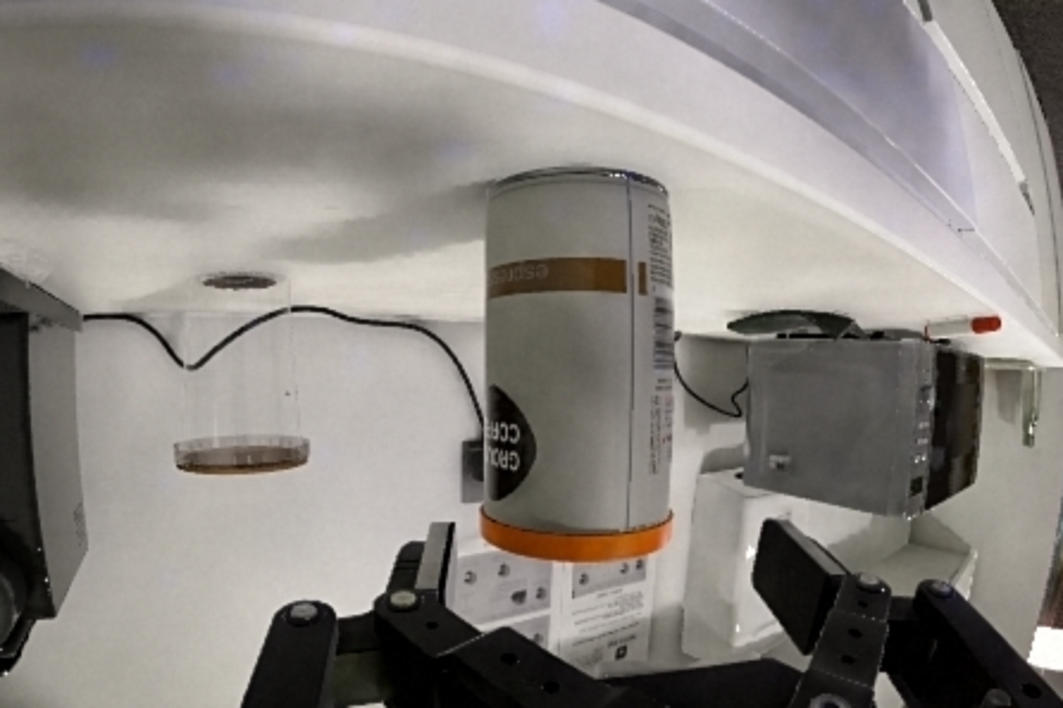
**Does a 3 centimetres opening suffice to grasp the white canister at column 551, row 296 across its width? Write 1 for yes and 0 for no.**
0

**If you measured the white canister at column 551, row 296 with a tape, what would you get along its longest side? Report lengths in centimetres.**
12.2 centimetres

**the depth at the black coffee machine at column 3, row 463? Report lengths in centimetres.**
30.3 centimetres

